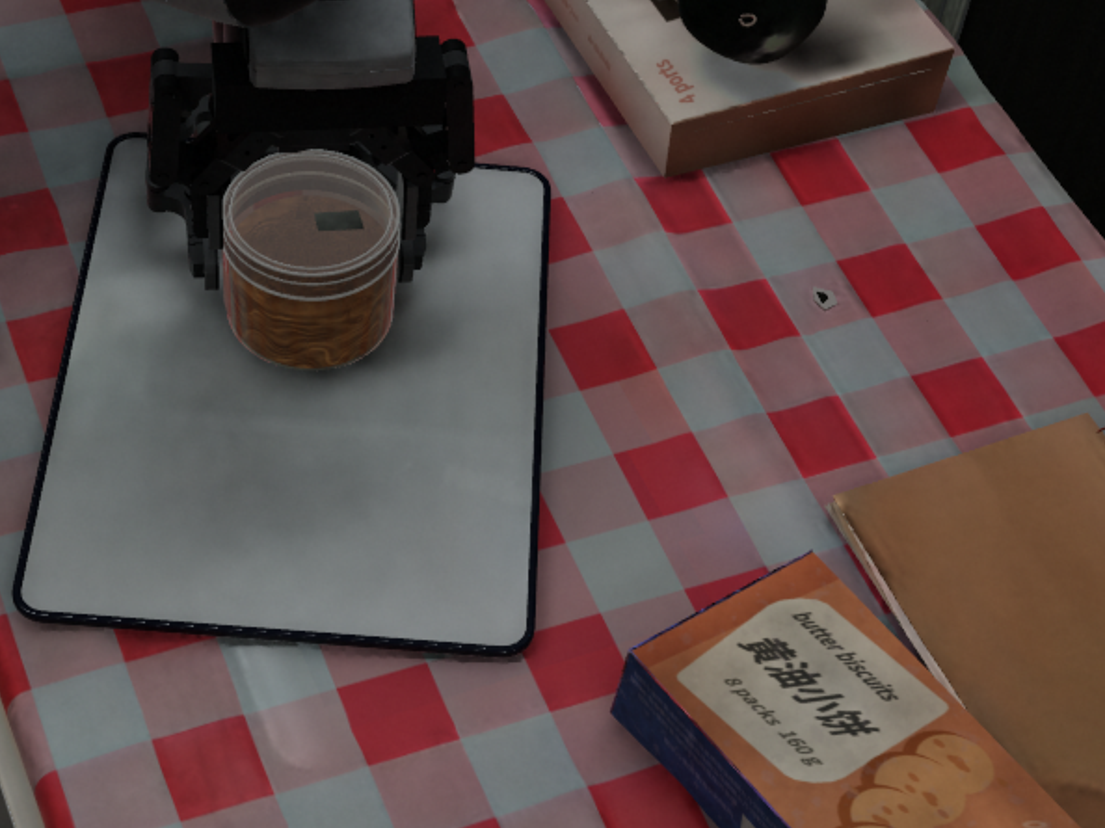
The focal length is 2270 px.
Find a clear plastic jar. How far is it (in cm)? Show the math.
Position in the image: (309, 328)
Edges: (225, 308), (392, 314)
Size in pixels = √((392 - 225)² + (314 - 308)²) = 167 px
Real size ≈ 7.9 cm
Distance = focal length · real size / size in pixels = 2270 · 7.9 / 167 = 107.4 cm
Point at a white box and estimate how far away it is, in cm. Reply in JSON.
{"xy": [689, 149], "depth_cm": 118.3}
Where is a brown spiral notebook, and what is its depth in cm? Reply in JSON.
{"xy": [1079, 635], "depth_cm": 102.0}
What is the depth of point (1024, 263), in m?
1.181
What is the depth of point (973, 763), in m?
0.928
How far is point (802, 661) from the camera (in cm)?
95.0
